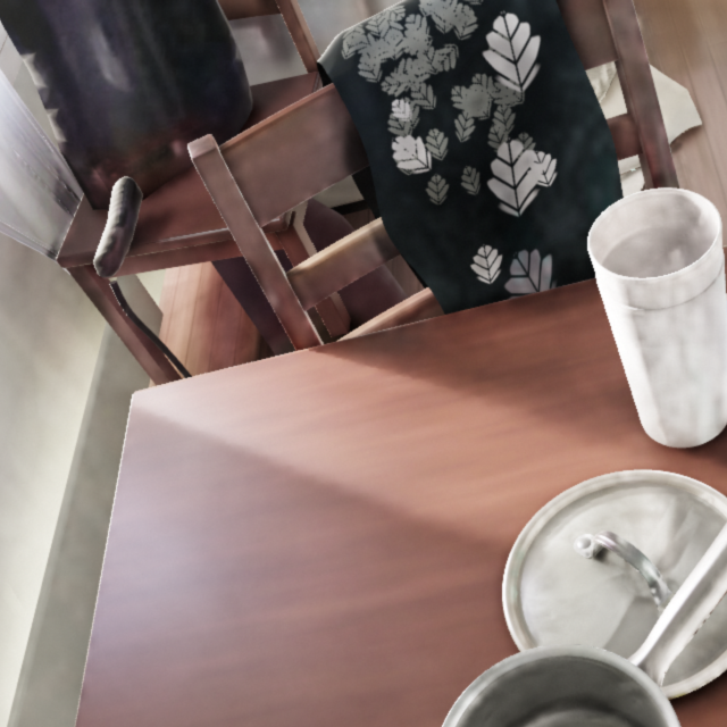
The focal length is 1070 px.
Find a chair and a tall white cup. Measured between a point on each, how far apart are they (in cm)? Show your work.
Chair: at (134, 223), depth ≈ 170.4 cm
Tall white cup: at (688, 386), depth ≈ 78.0 cm
Offset across the image ≈ 74.5 cm
Depth offset = 170.4 - 78.0 = 92.4 cm
Distance = √(offset across the image² + depth offset²) = √(74.5² + 92.4²) = 118.7 cm
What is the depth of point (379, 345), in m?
1.012
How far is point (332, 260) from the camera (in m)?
1.031
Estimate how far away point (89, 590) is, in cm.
185.9
